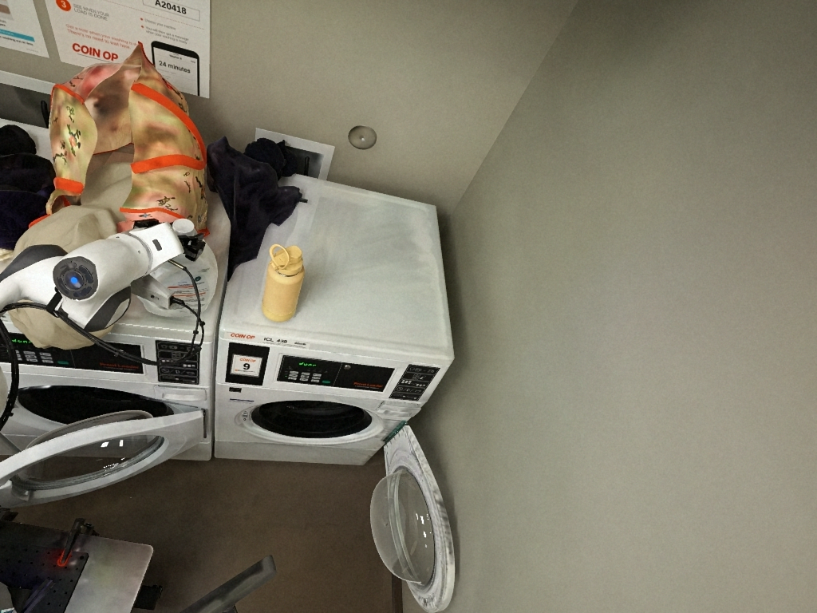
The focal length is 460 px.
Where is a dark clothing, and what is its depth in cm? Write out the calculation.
Location: (232, 182)
Edges: (224, 209), (300, 192)
Size in the image = sqrt((300 - 224)^2 + (209 - 192)^2) = 78 px
True size: about 24.5 cm
Distance = focal length * true size / size in the image = 460 * 24.5 / 78 = 144.5 cm
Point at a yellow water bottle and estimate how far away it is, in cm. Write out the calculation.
Location: (283, 290)
Edges: (264, 289), (299, 294)
Size in the image = sqrt((299 - 264)^2 + (294 - 289)^2) = 35 px
True size: about 8.7 cm
Distance = focal length * true size / size in the image = 460 * 8.7 / 35 = 114.3 cm
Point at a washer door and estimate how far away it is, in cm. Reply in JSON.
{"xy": [137, 447], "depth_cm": 163.2}
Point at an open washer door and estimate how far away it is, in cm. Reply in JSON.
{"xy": [419, 541], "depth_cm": 150.4}
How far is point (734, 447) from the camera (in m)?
0.740
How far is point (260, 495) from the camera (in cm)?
208.8
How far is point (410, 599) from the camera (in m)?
1.890
